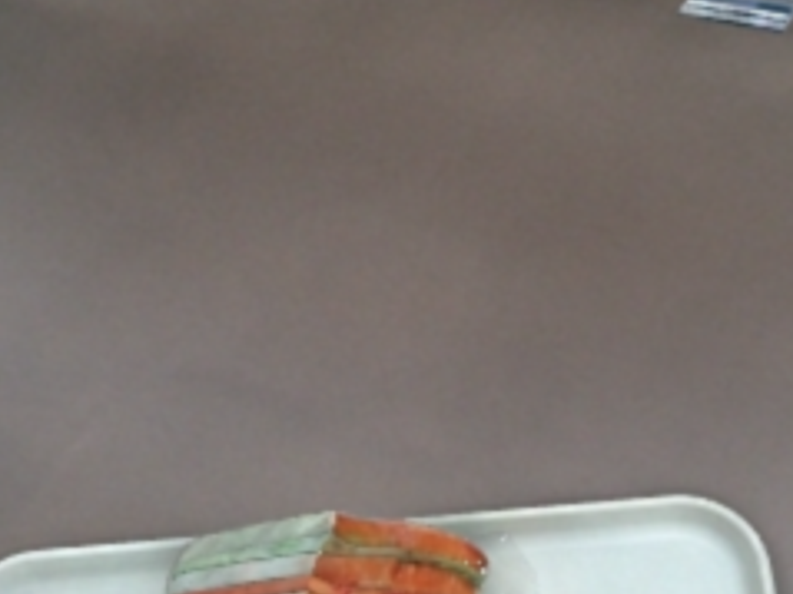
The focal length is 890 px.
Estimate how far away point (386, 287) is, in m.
0.512
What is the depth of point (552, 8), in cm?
64.2
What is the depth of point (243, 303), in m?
0.519
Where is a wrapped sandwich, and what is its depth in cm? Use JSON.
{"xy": [277, 569], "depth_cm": 31.6}
